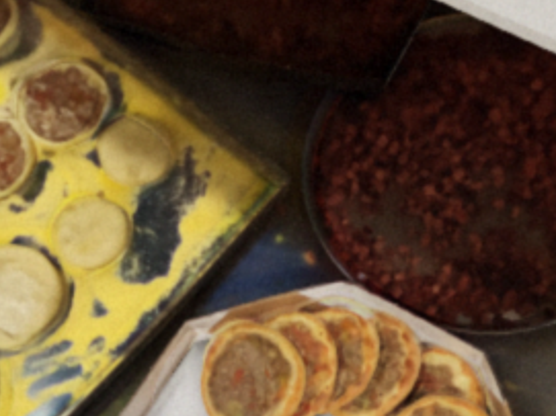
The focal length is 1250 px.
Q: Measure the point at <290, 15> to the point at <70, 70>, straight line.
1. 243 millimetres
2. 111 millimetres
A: 1.
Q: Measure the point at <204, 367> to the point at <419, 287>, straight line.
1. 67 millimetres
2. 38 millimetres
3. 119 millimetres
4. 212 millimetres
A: 4.
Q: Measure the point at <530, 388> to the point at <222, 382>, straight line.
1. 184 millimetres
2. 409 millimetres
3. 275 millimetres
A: 3.
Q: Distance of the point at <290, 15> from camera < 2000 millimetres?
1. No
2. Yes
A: 2.
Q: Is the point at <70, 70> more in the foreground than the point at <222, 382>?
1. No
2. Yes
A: 1.
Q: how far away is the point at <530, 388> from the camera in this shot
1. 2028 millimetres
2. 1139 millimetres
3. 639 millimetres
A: 2.
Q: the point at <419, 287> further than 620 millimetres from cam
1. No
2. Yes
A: 2.
